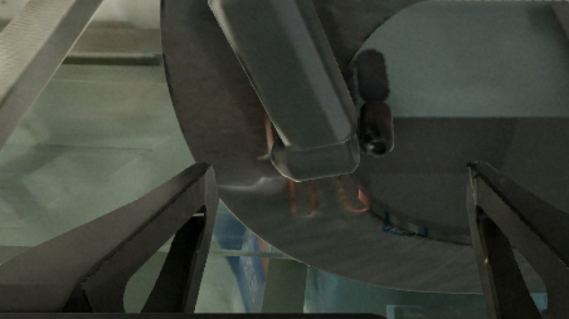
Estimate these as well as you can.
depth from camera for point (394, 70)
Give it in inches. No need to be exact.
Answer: 12 inches
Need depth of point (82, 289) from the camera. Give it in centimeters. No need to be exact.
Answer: 9 centimeters
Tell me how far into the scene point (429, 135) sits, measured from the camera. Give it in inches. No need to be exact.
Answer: 13 inches
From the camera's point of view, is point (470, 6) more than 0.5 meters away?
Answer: No
